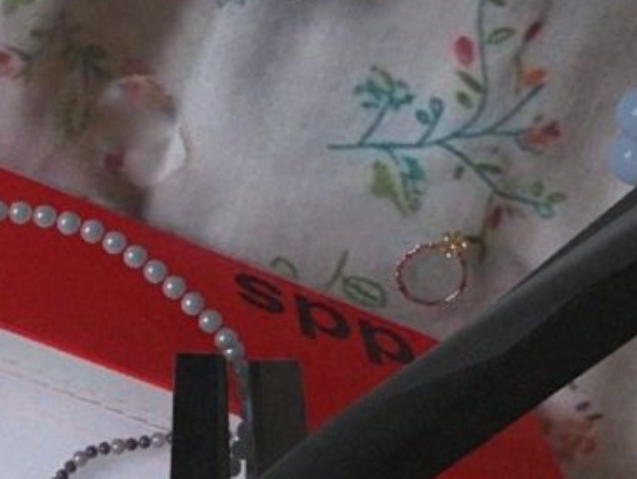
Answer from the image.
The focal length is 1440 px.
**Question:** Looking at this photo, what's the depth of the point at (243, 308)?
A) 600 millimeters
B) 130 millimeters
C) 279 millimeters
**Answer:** C

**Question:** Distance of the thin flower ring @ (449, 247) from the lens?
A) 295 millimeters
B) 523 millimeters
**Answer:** A

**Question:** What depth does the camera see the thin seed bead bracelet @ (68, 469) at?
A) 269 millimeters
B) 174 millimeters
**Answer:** A

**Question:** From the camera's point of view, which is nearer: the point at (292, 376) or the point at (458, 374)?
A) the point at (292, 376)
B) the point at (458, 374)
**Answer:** B

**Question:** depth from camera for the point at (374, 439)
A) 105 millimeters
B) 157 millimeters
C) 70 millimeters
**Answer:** C

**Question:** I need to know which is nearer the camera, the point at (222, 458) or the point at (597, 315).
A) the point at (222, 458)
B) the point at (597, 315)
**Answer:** B

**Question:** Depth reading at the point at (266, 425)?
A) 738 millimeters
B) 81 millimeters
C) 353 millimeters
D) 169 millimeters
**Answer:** D

